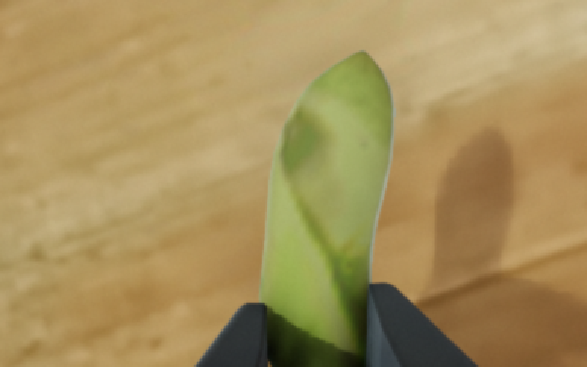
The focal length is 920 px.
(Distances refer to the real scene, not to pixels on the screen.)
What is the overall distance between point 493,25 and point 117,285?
3.35 inches

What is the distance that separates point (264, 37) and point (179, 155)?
1.05 inches

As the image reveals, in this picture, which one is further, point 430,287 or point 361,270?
point 430,287

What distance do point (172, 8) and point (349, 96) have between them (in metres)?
0.066

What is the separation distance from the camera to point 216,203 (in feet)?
0.562

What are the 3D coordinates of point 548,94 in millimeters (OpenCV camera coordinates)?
(46, -16, 166)

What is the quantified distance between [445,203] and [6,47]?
8.4cm

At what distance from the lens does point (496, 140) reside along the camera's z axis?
16.9cm

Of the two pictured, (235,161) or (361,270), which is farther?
(235,161)

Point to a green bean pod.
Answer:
(307, 307)

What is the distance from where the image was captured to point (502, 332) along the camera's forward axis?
0.180 metres

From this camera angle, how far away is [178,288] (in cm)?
17.6

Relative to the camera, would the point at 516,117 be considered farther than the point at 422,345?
Yes

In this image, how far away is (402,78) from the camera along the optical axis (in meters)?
0.165

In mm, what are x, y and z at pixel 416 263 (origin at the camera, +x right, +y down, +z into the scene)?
(23, 15, 175)

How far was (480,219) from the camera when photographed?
0.173m

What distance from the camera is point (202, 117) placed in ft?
0.546

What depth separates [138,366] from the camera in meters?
0.181
